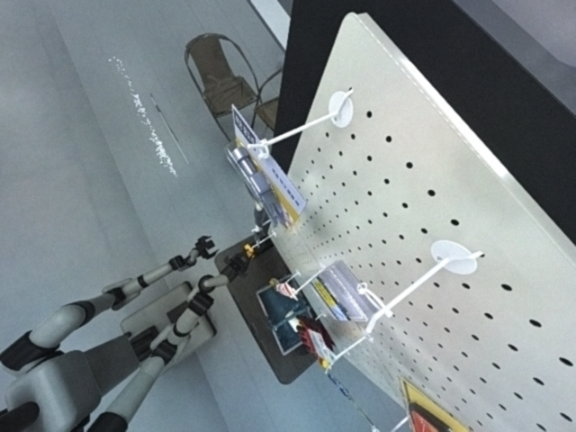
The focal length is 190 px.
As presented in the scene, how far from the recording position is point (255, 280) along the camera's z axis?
1073mm

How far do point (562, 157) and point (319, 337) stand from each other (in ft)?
1.691

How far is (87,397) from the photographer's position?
57.2 centimetres

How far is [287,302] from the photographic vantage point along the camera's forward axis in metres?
1.063

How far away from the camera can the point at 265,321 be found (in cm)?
101.9

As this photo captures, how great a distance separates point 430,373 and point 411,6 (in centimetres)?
43.9

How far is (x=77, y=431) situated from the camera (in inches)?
21.16

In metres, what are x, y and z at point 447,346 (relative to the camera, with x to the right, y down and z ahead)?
(0.190, 0.154, 0.227)

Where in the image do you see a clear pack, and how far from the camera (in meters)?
(349, 291), 0.184 meters

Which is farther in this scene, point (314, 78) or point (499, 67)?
point (314, 78)

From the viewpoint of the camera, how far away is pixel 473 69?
13.4 cm

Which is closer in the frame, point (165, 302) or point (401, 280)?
point (401, 280)

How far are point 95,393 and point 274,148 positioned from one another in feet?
3.036

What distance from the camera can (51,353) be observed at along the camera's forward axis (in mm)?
582

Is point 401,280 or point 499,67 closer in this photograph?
point 499,67

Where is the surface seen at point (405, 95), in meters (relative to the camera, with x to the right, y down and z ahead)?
(0.087, -0.089, 0.142)

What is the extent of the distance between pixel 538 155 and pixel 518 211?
4.7cm

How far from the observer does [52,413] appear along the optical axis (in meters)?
0.503
